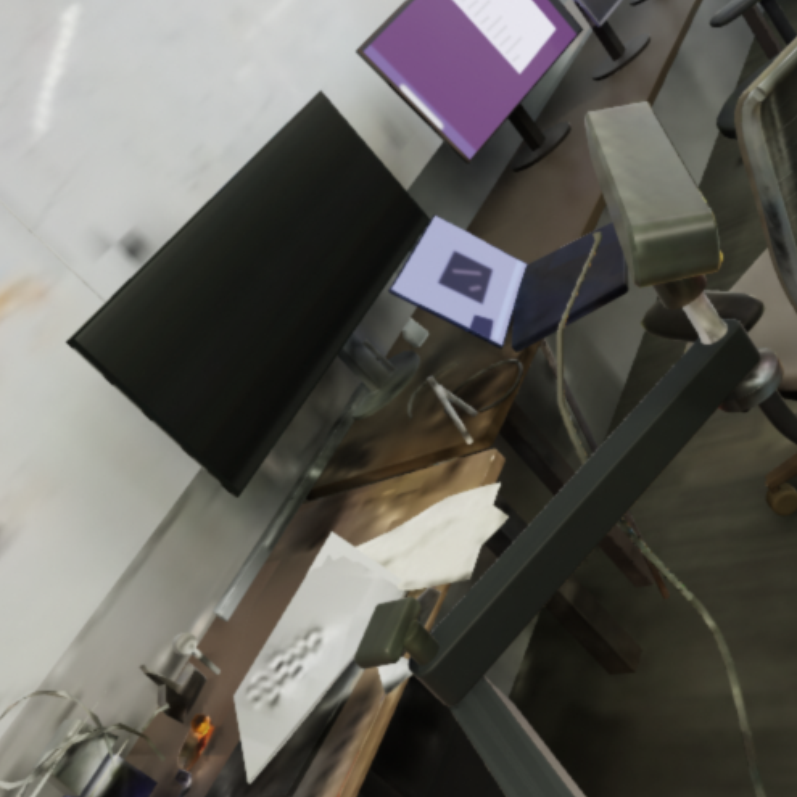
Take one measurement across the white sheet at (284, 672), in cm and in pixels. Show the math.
Real span ≈ 27.7 cm
Edges: (238, 729), (370, 568)
Span in pixels = √((370 − 238)² + (729 − 568)²) = 208 px
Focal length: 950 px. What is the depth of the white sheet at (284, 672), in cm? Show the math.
Depth = focal length × real span / span in pixels = 950 × 27.7 / 208 = 126.5 cm
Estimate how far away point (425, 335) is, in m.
2.105
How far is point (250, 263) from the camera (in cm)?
179.2
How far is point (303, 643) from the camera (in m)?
1.329
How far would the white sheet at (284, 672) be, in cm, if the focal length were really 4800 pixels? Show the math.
Depth = focal length × real span / span in pixels = 4800 × 27.7 / 208 = 639.2 cm
